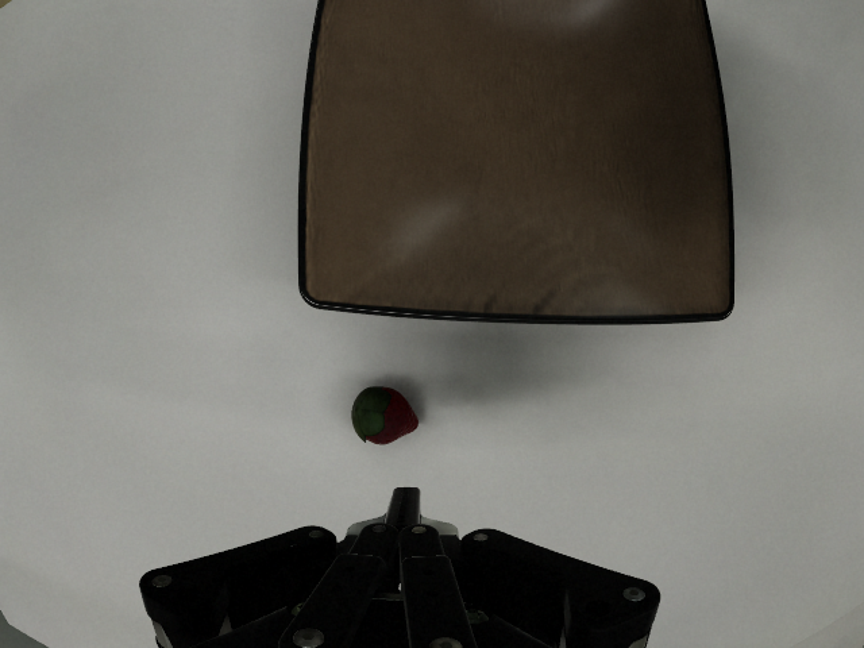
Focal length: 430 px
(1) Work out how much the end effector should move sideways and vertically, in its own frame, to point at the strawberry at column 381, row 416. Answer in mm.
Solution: Left: 16 millimeters / up: 28 millimeters
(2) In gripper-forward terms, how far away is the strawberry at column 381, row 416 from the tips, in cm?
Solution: 5.2 centimeters
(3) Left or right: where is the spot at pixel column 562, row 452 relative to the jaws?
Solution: Right
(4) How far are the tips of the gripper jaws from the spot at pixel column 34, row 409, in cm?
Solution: 34.1 centimeters
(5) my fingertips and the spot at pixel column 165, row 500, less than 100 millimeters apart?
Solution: No
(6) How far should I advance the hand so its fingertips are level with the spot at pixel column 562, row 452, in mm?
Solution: 88 millimeters
